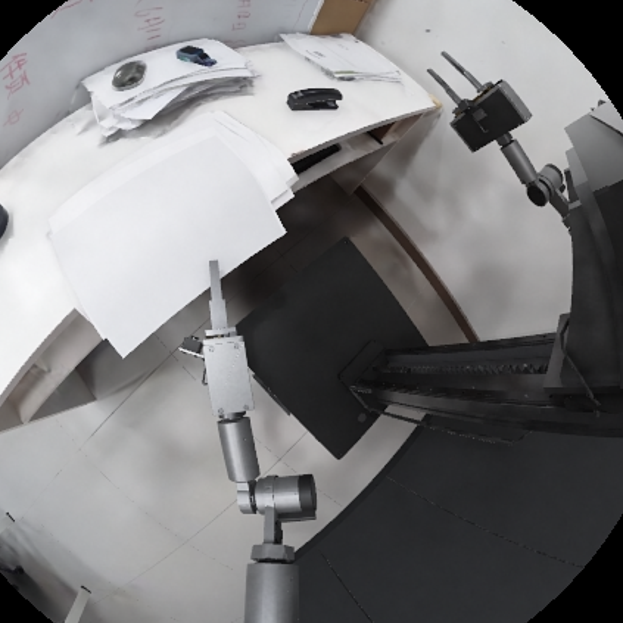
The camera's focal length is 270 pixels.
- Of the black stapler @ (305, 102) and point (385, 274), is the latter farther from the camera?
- yes
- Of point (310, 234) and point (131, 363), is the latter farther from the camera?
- no
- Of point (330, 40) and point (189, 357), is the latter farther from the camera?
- yes
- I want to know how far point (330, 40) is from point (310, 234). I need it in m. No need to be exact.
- approx. 0.83 m
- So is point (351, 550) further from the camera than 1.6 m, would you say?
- no
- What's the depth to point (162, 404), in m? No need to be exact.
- approx. 0.85 m
